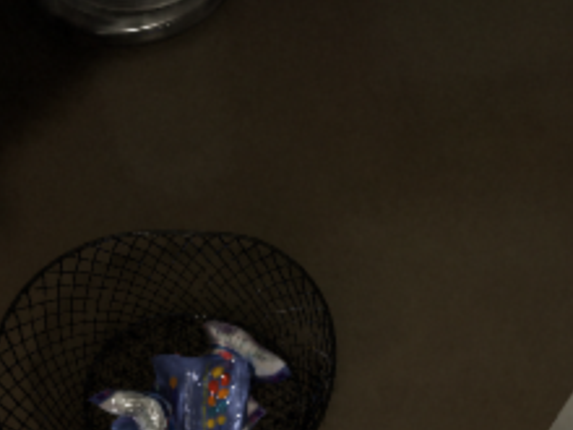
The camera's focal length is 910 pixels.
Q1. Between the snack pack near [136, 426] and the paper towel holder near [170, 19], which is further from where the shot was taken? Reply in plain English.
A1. The paper towel holder is the more distant one.

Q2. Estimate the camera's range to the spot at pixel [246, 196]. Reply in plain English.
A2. It's roughly 28.5 in from the lens.

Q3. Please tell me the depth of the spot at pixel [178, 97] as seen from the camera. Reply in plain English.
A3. 30.1 in from the camera.

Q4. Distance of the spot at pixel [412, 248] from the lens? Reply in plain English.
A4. Estimated at 27.5 in.

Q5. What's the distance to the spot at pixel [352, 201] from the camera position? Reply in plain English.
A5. Approximately 28.3 in.

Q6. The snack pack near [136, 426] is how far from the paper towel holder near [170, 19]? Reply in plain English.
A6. Best guess: 13.7 in.

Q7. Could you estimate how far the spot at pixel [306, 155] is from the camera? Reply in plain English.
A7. The depth is 29.1 in.

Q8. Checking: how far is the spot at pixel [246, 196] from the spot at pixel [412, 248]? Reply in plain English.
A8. Looks like 5.4 in.

